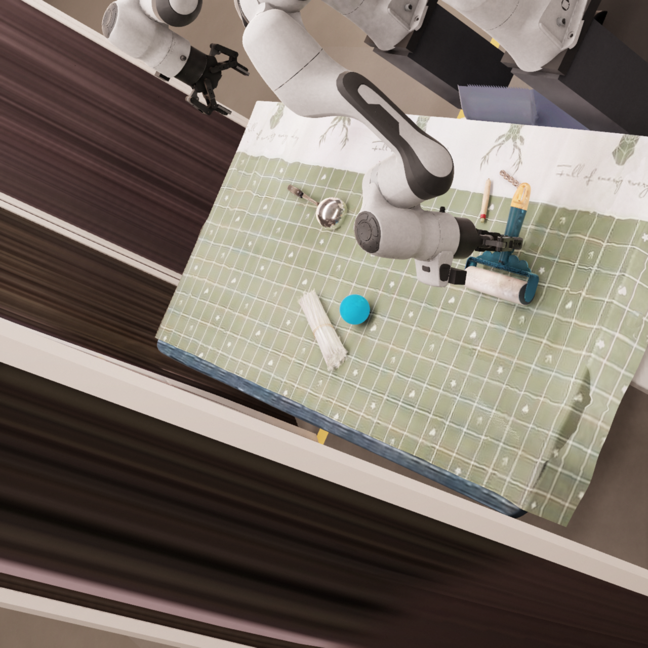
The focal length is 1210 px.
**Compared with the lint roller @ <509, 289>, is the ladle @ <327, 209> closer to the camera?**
no

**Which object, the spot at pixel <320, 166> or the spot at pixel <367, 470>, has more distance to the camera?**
the spot at pixel <320, 166>

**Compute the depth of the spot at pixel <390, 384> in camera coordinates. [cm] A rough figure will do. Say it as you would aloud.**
two hundred forty centimetres

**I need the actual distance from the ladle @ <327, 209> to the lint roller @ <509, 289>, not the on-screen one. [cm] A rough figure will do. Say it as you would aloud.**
sixty-four centimetres

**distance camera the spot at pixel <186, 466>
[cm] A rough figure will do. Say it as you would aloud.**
one hundred forty-five centimetres

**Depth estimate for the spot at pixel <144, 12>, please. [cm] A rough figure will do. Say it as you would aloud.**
two hundred forty-five centimetres

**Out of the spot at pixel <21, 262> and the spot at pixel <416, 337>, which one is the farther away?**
the spot at pixel <21, 262>

